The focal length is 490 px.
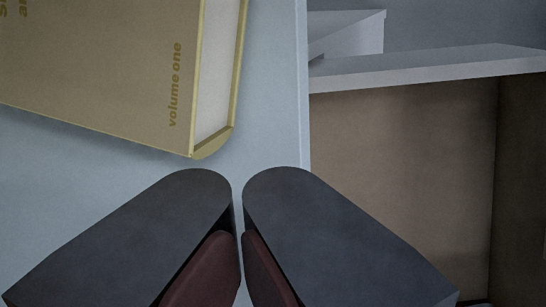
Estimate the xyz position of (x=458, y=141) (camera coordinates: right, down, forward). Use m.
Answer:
(0.196, -0.012, 0.513)

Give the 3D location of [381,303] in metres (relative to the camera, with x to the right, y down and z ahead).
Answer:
(0.021, 0.029, 0.094)

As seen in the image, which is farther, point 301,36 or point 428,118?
point 428,118

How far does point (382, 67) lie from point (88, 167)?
9.51 inches

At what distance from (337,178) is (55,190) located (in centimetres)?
30.2

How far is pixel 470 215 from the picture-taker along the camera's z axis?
0.539 metres

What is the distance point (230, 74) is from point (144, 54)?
4.4 cm

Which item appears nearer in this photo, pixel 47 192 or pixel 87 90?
pixel 87 90

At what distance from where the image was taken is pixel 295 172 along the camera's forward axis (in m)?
0.125

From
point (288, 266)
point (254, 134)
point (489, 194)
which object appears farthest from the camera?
point (489, 194)

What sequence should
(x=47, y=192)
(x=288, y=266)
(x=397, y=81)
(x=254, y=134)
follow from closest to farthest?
(x=288, y=266) → (x=254, y=134) → (x=47, y=192) → (x=397, y=81)

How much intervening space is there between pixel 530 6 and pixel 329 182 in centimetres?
53.8

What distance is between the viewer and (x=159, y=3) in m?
0.176

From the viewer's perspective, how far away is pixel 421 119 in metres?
0.503

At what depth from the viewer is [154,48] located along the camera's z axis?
18.3 cm

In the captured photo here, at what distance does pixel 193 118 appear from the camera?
0.616ft

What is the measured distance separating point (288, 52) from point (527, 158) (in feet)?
1.123

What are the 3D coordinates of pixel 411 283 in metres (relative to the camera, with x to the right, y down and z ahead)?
(0.028, 0.026, 0.097)

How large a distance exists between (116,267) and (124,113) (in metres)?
0.107

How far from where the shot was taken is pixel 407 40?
0.887 metres

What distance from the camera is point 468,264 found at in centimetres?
55.7

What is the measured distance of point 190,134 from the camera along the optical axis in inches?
7.49

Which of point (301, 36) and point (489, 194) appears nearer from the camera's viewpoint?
point (301, 36)
